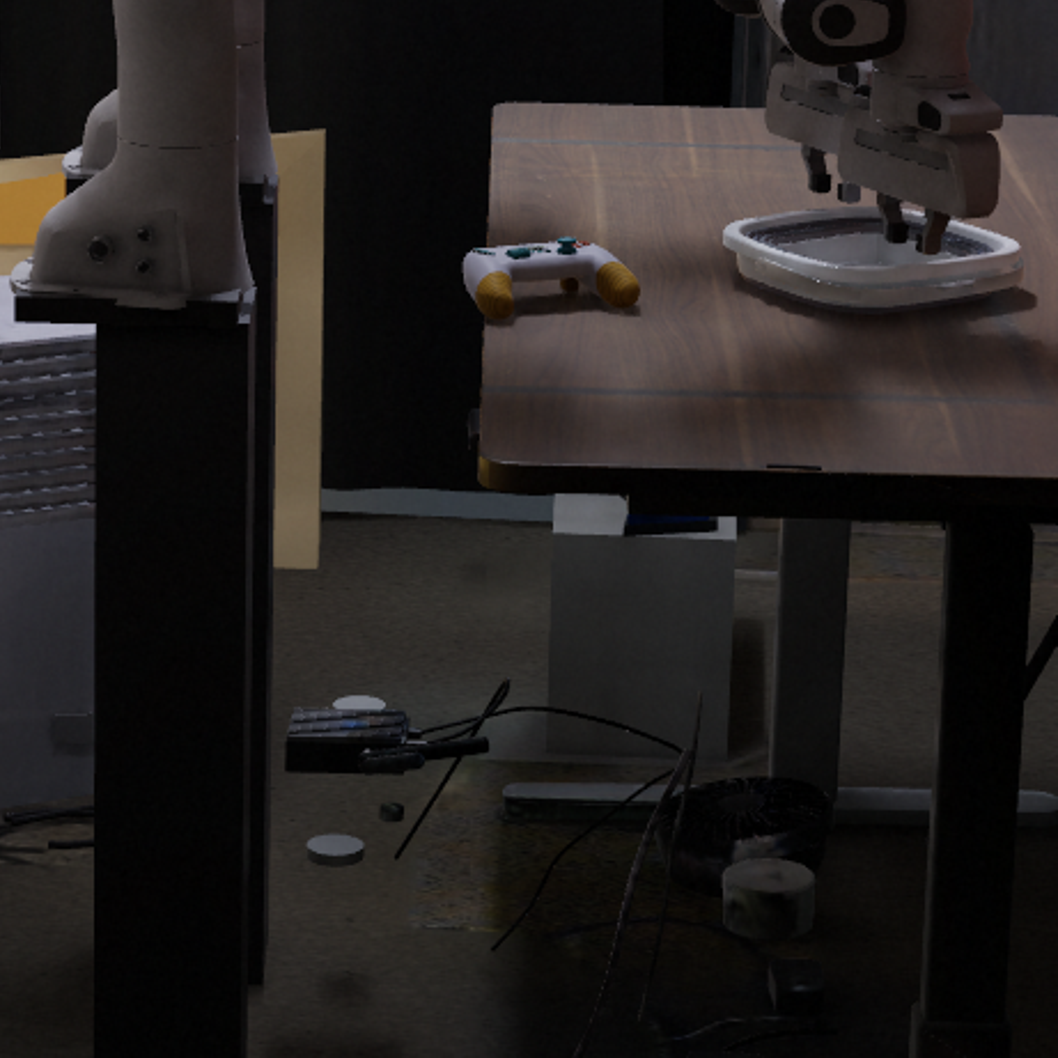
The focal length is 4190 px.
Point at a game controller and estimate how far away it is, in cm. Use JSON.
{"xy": [565, 255], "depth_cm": 388.5}
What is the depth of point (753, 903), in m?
4.65
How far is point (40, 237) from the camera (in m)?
3.84
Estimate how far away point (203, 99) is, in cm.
378.7
